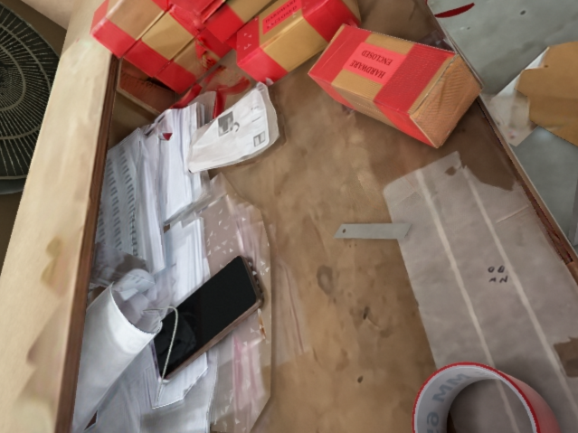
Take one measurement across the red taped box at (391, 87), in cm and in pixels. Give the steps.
Real size ≈ 9.6 cm
Endpoints: (377, 119), (413, 42)
Size in pixels = √((413 - 377)² + (119 - 42)²) = 85 px
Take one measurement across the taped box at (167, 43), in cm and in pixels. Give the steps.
Real size ≈ 6.8 cm
Endpoints: (151, 27), (177, 53)
Size in pixels = √((177 - 151)² + (53 - 27)²) = 37 px
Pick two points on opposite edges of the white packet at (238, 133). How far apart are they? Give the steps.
Real size ≈ 16.0 cm
Endpoints: (191, 170), (274, 107)
Size in pixels = √((274 - 191)² + (170 - 107)²) = 104 px
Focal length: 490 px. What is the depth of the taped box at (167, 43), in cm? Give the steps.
Distance = focal length × real size / size in pixels = 490 × 6.8 / 37 = 90.1 cm
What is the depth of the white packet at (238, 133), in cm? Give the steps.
Distance = focal length × real size / size in pixels = 490 × 16.0 / 104 = 75.4 cm
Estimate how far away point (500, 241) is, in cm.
43.6
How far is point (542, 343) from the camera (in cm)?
38.2
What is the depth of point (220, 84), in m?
0.897
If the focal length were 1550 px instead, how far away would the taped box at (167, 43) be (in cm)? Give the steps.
Distance = focal length × real size / size in pixels = 1550 × 6.8 / 37 = 284.9 cm
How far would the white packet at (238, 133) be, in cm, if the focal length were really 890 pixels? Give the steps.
Distance = focal length × real size / size in pixels = 890 × 16.0 / 104 = 136.9 cm
